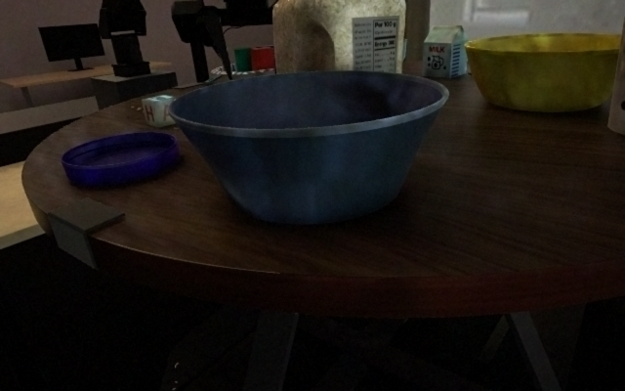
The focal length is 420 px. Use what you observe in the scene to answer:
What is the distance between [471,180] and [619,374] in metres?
0.859

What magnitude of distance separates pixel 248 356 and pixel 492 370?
1.311 feet

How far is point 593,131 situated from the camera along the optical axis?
37.1 cm

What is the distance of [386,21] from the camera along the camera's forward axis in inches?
13.98

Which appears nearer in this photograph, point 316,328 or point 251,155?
point 251,155

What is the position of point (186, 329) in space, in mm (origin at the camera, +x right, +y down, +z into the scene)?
(-530, 563, 1743)

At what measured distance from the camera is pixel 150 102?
1.549ft

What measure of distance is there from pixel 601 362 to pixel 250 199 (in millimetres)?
966

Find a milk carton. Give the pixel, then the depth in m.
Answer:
[437, 47], 0.643 m

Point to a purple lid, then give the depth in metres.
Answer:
(127, 155), 0.385 metres

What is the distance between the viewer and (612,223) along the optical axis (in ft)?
0.742

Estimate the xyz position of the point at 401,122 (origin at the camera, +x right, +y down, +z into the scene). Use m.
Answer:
(0.044, -0.036, 0.207)

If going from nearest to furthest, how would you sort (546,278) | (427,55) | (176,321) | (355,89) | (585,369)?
1. (546,278)
2. (355,89)
3. (427,55)
4. (585,369)
5. (176,321)

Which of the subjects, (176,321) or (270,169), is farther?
(176,321)

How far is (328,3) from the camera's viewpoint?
1.074 feet

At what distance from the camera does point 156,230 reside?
0.252m

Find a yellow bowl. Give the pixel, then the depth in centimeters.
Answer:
(505, 69), 42.4 centimeters

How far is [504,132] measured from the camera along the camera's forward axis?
385mm

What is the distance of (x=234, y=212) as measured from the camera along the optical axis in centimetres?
26.7

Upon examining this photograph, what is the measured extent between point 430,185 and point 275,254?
12.8cm

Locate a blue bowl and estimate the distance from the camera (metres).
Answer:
[341, 168], 0.215 metres
